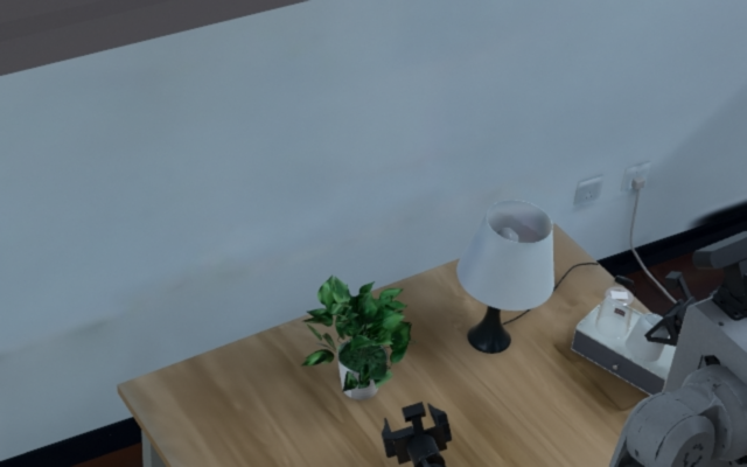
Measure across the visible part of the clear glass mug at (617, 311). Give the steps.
True size ~ 11.6 cm
Opposite edges: (600, 333), (632, 293)
Size in the image = sqrt((632 - 600)**2 + (333 - 293)**2) = 51 px
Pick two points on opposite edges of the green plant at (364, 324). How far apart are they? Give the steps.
True size ~ 23.3 cm
Opposite edges: (338, 279), (392, 374)
Size in the image = sqrt((392 - 338)**2 + (374 - 279)**2) = 109 px
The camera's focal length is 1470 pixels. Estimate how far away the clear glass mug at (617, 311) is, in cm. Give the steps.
Distance = focal length * true size / size in the image = 1470 * 11.6 / 51 = 334.4 cm
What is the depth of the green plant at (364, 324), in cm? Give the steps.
Distance = focal length * true size / size in the image = 1470 * 23.3 / 109 = 314.2 cm
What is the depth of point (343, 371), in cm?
309.5
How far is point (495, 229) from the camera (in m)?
3.22
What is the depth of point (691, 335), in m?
2.42
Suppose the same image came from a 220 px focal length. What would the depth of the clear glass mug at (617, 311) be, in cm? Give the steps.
Distance = focal length * true size / size in the image = 220 * 11.6 / 51 = 50.0 cm
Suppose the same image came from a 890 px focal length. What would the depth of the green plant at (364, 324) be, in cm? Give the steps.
Distance = focal length * true size / size in the image = 890 * 23.3 / 109 = 190.2 cm
